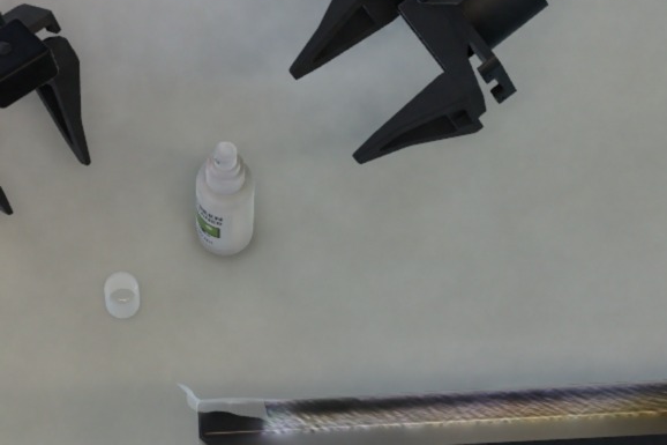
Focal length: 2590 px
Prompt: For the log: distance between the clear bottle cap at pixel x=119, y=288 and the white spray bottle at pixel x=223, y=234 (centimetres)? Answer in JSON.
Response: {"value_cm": 7}

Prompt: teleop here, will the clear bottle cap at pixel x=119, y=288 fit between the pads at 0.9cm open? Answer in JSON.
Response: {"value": false}

